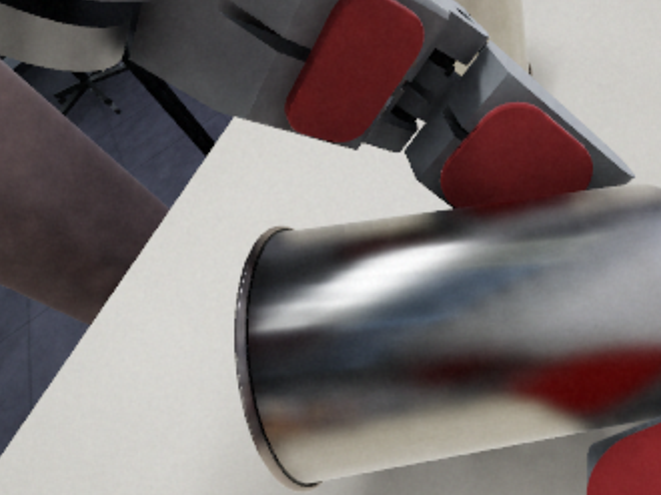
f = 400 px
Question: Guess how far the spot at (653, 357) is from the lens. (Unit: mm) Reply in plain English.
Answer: In this image, the depth of the spot at (653, 357) is roughly 58 mm.

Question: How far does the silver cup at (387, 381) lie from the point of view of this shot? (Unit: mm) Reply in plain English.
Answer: In camera coordinates, the silver cup at (387, 381) has a depth of 67 mm.

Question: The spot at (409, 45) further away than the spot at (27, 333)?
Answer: nope

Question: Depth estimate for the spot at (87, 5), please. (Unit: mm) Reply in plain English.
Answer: The z-distance from the camera to the spot at (87, 5) is 70 mm.

